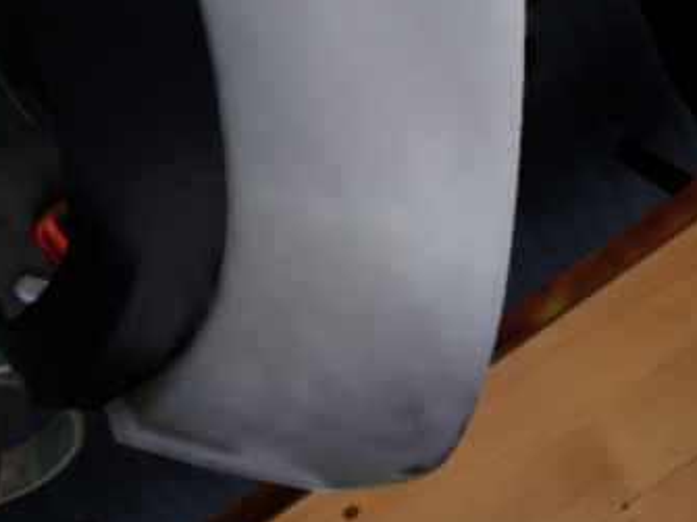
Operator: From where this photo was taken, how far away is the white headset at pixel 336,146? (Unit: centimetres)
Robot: 12.9cm
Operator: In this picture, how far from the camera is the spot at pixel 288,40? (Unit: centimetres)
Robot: 12.7cm
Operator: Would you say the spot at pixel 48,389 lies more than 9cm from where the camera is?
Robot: Yes
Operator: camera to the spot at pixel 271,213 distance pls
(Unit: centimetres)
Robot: 14.0cm
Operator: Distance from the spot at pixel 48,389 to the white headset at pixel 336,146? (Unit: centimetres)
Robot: 9.7cm
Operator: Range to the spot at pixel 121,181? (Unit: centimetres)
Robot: 14.3cm
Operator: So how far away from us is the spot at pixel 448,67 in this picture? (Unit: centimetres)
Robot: 11.8cm
